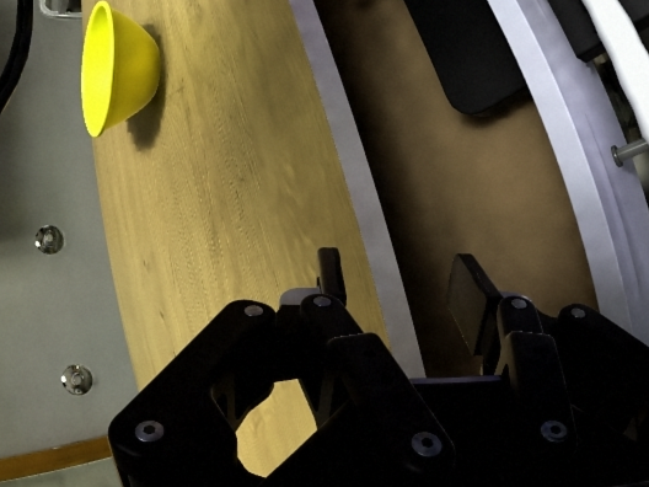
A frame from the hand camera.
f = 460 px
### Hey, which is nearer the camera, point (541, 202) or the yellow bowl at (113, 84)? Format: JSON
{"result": "point (541, 202)"}

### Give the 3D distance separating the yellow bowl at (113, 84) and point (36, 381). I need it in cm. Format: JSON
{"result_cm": 84.5}

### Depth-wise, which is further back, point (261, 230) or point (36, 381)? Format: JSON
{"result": "point (36, 381)"}

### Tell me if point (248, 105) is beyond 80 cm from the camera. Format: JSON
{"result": false}

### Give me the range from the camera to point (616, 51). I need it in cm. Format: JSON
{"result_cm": 22.0}

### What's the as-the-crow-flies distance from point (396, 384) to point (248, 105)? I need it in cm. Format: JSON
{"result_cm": 31.9}

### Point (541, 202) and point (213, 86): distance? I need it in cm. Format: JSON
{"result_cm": 30.6}

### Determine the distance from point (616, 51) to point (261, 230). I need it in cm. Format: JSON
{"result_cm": 29.3}

